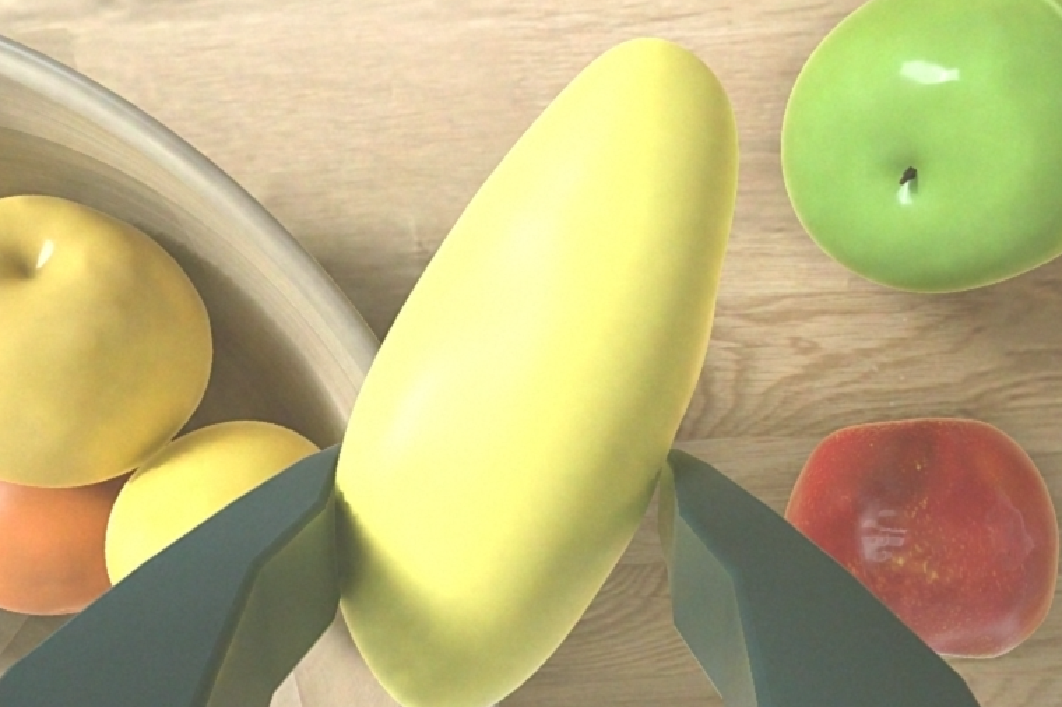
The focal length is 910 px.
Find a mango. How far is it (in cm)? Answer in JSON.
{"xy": [509, 429], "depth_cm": 13.0}
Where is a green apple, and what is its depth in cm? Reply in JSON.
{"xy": [1015, 130], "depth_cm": 20.0}
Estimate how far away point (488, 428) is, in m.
0.131
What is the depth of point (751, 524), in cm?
13.0
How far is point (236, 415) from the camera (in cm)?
31.4
